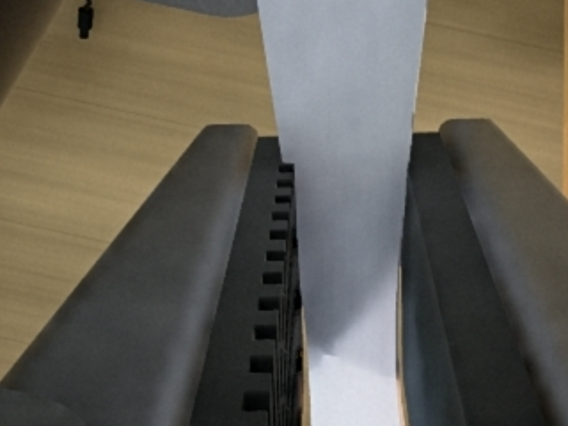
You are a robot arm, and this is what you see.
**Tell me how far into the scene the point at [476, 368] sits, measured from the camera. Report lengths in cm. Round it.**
6

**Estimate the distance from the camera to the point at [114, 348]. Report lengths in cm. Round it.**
6

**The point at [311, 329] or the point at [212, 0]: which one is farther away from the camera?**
point at [212, 0]

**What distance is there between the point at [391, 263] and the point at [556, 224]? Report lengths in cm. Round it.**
3

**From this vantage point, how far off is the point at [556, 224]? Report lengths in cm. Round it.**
8

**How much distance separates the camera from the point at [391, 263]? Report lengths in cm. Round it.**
11

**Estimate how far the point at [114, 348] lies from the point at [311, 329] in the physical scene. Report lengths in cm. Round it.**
5

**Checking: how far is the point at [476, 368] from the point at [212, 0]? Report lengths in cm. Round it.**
113

